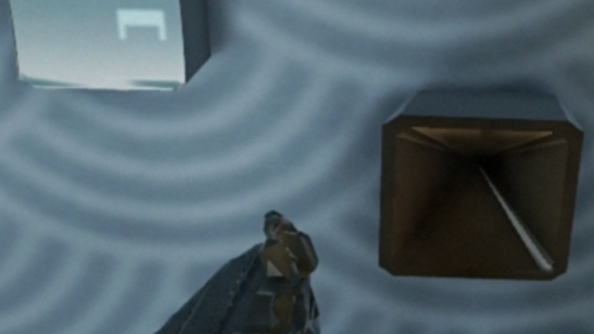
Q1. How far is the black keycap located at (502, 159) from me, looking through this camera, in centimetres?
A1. 12.1

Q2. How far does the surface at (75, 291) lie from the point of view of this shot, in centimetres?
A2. 14.1

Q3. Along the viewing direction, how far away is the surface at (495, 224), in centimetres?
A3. 12.3

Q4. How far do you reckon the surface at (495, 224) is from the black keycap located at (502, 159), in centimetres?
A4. 0.6

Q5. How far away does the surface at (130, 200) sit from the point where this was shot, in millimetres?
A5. 134

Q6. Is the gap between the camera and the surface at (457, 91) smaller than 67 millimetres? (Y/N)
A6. N.

